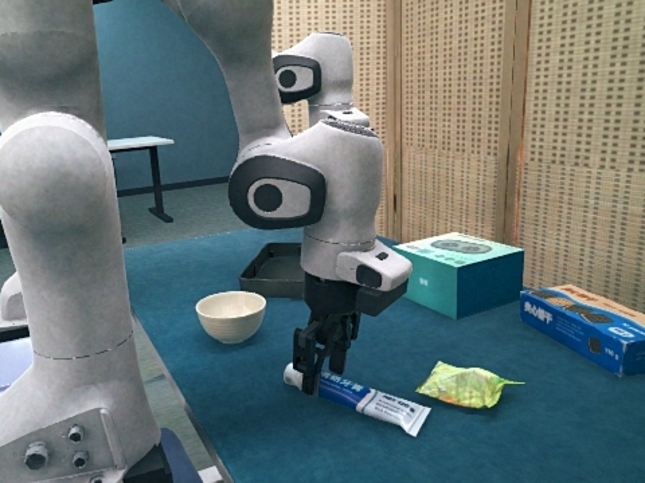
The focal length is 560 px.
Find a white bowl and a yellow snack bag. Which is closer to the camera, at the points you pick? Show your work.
White bowl: at (233, 321), depth ≈ 89.0 cm
Yellow snack bag: at (475, 383), depth ≈ 70.5 cm
Depths: 70.5 < 89.0
Closer to the camera: yellow snack bag
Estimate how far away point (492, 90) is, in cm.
142.1
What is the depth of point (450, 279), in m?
0.96
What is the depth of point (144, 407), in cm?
64.6
